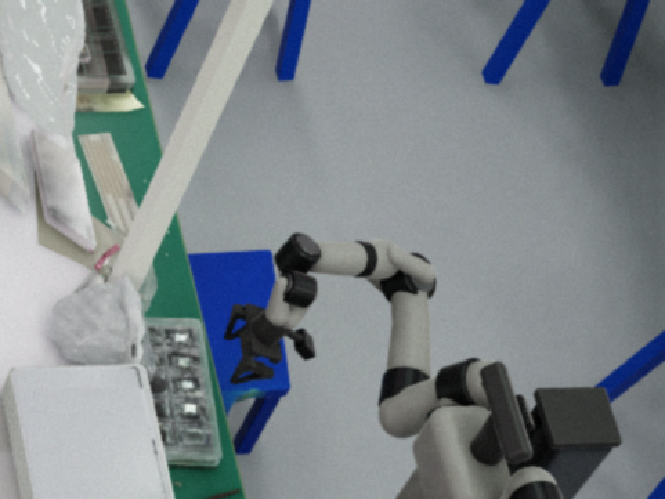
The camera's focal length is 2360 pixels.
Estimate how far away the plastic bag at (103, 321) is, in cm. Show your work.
Physical size ≈ 15.1 cm
Edges: (51, 321), (146, 322)
Size in the image = sqrt((146 - 51)^2 + (322 - 321)^2) = 95 px
Distance from the camera = focal length * physical size / size in the image = 2360 * 15.1 / 95 = 375.1 cm
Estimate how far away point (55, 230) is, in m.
3.878
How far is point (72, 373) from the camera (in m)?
3.637
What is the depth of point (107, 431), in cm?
359.6
